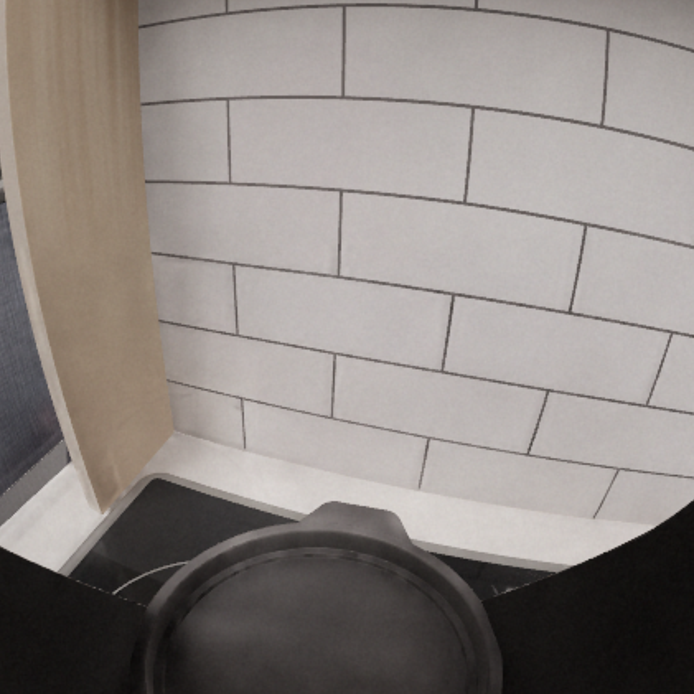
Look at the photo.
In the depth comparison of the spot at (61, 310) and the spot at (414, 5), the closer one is the spot at (414, 5).
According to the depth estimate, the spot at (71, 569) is 177 millimeters from the camera.
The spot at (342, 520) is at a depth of 100 millimeters.
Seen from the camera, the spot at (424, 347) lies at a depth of 212 millimeters.
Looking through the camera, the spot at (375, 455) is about 247 millimeters away.
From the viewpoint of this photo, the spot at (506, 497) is 238 millimeters away.
